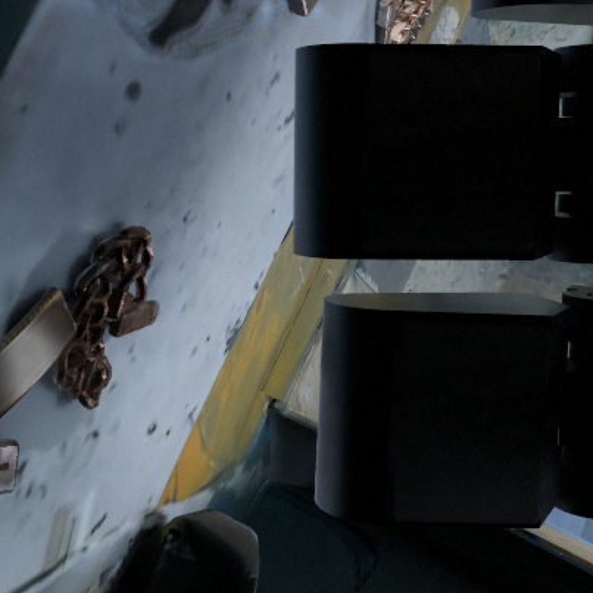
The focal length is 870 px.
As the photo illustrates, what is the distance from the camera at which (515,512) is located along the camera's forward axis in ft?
0.379

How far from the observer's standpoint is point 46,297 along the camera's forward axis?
165 mm

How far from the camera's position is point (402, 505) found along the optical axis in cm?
11.4

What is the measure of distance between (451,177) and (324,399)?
0.034 metres

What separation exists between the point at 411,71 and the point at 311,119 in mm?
15

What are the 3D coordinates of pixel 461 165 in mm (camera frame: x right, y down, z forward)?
(22, -17, 114)

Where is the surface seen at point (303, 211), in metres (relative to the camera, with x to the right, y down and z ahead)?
(0.001, -0.012, 0.119)

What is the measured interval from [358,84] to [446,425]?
0.046 m

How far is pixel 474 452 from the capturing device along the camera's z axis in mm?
114

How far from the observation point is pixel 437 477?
114mm

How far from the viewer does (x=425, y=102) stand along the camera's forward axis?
0.112 meters

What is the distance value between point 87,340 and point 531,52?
0.362 feet

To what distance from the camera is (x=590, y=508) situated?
0.126 metres

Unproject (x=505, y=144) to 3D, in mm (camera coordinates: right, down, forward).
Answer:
(27, -20, 114)

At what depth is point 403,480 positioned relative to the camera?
114 millimetres

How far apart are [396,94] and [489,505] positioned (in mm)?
54

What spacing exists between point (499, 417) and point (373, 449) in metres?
0.017

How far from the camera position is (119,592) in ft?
0.839
